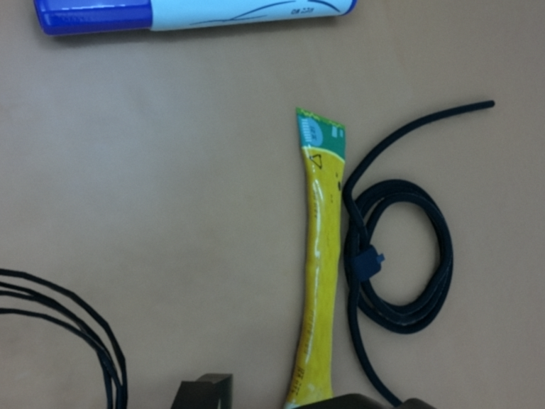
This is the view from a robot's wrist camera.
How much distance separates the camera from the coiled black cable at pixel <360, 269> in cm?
Roughly 18.6 centimetres.

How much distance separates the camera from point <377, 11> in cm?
Roughly 21.3 centimetres.

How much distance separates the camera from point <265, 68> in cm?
Roughly 17.8 centimetres.

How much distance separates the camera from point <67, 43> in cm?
Roughly 14.0 centimetres.

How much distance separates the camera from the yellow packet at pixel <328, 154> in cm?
Roughly 18.7 centimetres.

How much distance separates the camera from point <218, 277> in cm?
Roughly 16.4 centimetres.

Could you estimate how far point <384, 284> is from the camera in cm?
Roughly 20.8 centimetres.

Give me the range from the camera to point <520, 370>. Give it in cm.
Roughly 26.2 centimetres.

